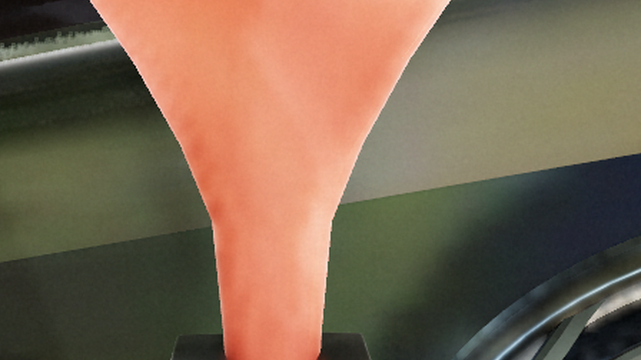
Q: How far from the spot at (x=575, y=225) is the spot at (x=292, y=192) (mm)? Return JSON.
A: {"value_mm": 116}
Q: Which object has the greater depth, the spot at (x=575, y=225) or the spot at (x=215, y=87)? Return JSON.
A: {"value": "spot at (x=575, y=225)"}
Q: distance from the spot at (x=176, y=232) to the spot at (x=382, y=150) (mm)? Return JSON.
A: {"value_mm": 47}
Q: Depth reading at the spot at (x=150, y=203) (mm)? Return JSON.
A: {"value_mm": 217}
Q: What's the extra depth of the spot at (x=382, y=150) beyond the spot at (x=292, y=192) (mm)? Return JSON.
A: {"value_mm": 90}
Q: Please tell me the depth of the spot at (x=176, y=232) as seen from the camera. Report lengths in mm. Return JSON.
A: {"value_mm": 221}
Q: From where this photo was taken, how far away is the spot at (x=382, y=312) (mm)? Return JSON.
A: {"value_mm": 232}
